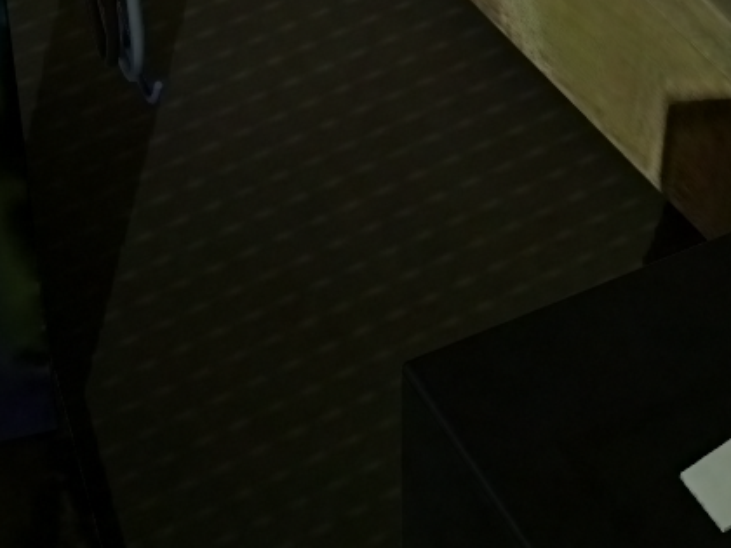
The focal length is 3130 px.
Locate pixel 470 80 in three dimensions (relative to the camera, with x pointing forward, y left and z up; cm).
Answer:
(226.6, -7.6, 14.0)

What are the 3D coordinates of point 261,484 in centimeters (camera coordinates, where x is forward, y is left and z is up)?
(202.1, 6.7, -13.5)

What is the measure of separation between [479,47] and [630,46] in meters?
0.23

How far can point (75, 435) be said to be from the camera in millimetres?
2049

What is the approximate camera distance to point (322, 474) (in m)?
2.03

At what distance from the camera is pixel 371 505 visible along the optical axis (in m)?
2.01

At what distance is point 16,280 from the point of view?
1.89 metres

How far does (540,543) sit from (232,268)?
761 mm

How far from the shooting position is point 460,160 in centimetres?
221.2

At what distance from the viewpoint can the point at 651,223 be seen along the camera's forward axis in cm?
217.1

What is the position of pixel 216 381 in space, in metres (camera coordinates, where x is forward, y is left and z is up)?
(2.079, 0.098, -0.071)

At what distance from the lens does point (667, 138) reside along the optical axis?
2.10 m

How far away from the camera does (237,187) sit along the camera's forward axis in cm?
219.7

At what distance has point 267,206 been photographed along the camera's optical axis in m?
2.19
